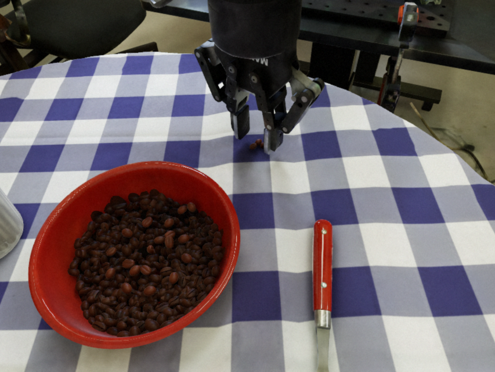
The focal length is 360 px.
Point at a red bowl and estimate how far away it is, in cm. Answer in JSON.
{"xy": [53, 285], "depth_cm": 27.7}
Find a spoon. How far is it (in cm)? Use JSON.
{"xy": [324, 290], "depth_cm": 29.6}
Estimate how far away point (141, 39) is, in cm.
194.8
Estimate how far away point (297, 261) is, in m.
0.325
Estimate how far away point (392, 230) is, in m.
0.340
